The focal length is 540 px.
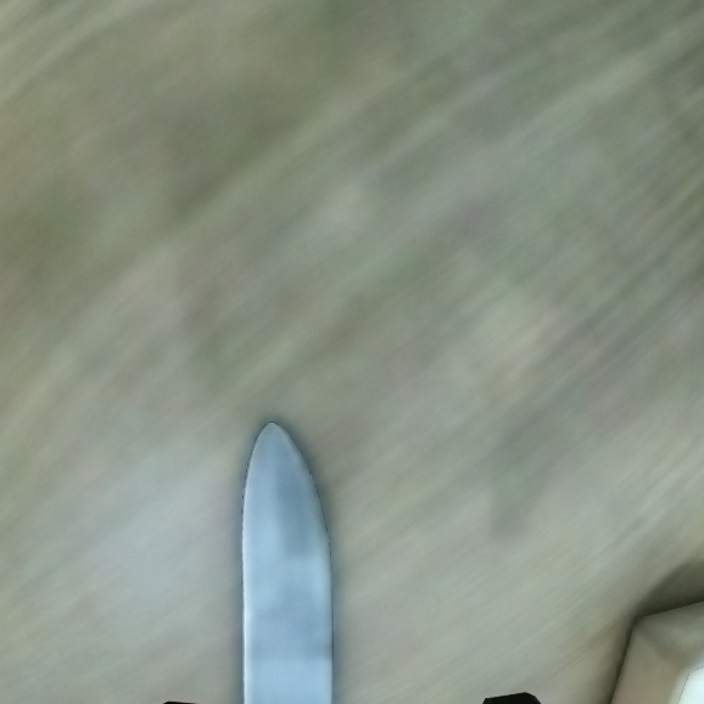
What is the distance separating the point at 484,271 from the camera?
0.099m

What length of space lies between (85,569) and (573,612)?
109 mm

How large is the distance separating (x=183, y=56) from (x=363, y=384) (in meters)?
0.073

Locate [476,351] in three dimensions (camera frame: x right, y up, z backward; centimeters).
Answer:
(2.4, 0.0, -10.0)

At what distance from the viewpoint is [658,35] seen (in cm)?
9.9

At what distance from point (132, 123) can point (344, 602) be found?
10.4 cm

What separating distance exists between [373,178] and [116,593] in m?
0.098

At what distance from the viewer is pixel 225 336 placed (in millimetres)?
96

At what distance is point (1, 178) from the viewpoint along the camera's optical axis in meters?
0.089

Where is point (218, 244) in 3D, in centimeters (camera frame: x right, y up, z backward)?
(-2.4, 2.0, -9.4)

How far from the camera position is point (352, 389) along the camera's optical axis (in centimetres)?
9.8

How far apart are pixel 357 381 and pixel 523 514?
0.044m

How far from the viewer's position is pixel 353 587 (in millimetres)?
102

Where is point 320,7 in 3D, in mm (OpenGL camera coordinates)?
(-5, 68, -92)

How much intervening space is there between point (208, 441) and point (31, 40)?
0.093 meters

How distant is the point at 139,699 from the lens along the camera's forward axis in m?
0.100

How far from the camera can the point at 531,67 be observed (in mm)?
97

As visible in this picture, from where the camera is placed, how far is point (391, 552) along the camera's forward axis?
10.2cm
